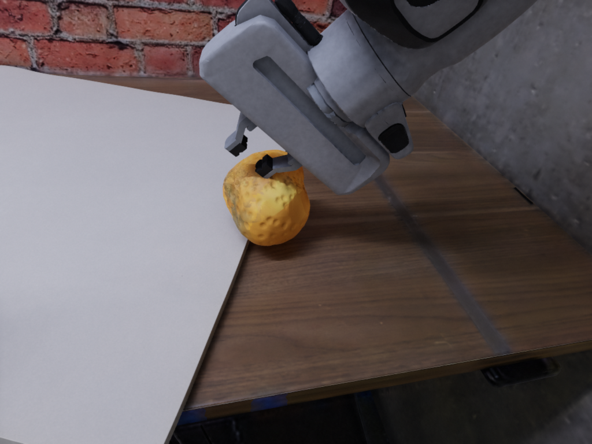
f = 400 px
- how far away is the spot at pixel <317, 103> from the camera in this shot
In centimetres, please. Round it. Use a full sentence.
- The spot at pixel <317, 103> appears at a camera distance of 33 cm.
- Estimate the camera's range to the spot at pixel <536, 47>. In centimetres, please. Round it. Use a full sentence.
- The estimated depth of the spot at pixel <536, 47> from the camera is 60 cm.
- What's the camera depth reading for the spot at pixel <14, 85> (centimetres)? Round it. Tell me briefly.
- The depth of the spot at pixel <14, 85> is 73 cm.
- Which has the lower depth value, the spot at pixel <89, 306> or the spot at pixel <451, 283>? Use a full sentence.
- Comparing the spot at pixel <89, 306> with the spot at pixel <451, 283>, the nearer to the camera is the spot at pixel <89, 306>.
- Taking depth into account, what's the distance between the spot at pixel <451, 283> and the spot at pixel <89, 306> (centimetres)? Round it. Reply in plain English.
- Straight-line distance, the spot at pixel <451, 283> to the spot at pixel <89, 306>: 39 cm.
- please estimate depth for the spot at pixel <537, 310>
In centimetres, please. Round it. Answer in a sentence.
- The distance from the camera to the spot at pixel <537, 310> comes out to 44 cm.
